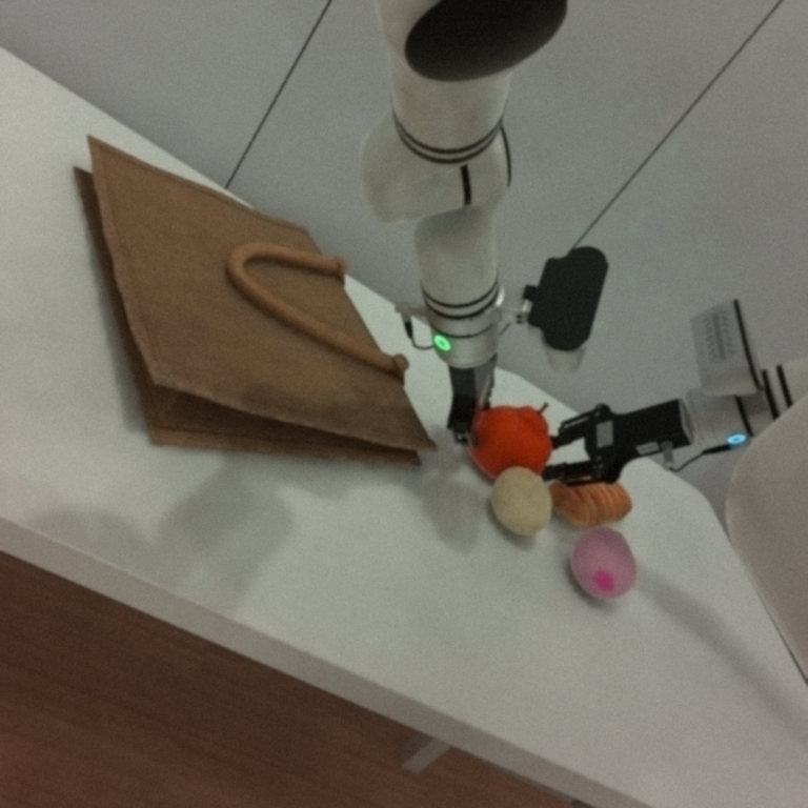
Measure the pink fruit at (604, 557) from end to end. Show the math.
Actual size ~ 6.6 cm
Endpoints: (604, 527), (604, 598)
Size in the image = 598 - 527 = 71 px
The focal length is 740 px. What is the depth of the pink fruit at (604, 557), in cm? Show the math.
Distance from the camera = focal length * actual size / size in the image = 740 * 6.6 / 71 = 68.8 cm
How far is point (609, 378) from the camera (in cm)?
103.7
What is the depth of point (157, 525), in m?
0.451
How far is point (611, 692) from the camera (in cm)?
60.5
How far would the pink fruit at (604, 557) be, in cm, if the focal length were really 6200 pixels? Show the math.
Distance from the camera = focal length * actual size / size in the image = 6200 * 6.6 / 71 = 576.3 cm
